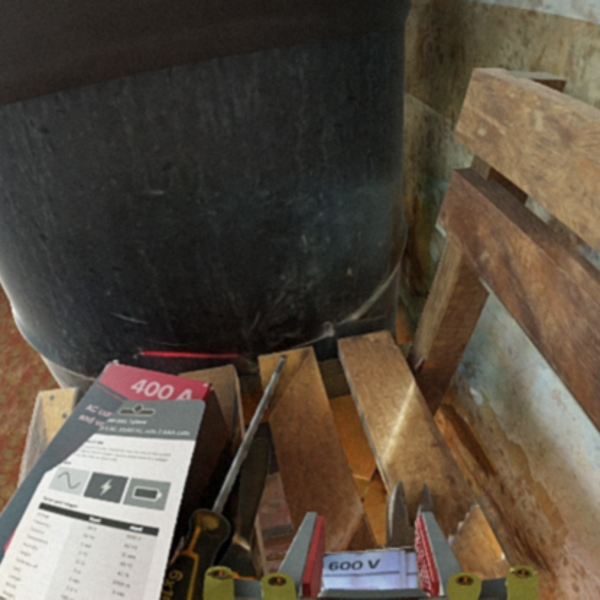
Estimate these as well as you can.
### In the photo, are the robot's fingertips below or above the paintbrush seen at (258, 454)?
Below.

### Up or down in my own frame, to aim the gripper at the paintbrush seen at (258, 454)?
Down.

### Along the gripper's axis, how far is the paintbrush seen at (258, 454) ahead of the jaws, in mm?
141 millimeters.

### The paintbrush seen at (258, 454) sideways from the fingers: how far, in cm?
Left 8.5 centimeters.

